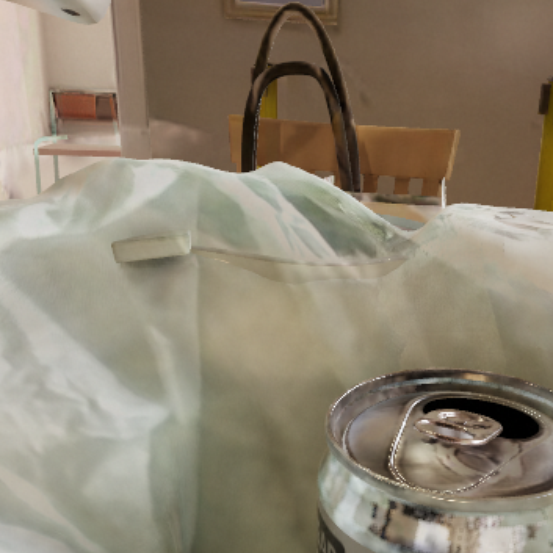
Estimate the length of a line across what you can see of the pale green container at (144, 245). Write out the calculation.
Real span ≈ 7.7 cm
Opposite edges: (113, 241), (386, 274)
Apparent span = √((386 - 113)² + (274 - 241)²) = 275 px
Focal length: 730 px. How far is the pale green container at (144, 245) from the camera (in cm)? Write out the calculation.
Depth = focal length · real span / apparent span = 730 · 7.7 / 275 = 20.4 cm
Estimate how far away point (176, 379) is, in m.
0.198
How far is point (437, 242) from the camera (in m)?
0.221
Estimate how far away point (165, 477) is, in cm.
18.5
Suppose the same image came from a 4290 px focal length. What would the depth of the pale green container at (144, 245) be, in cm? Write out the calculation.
Depth = focal length · real span / apparent span = 4290 · 7.7 / 275 = 120.1 cm
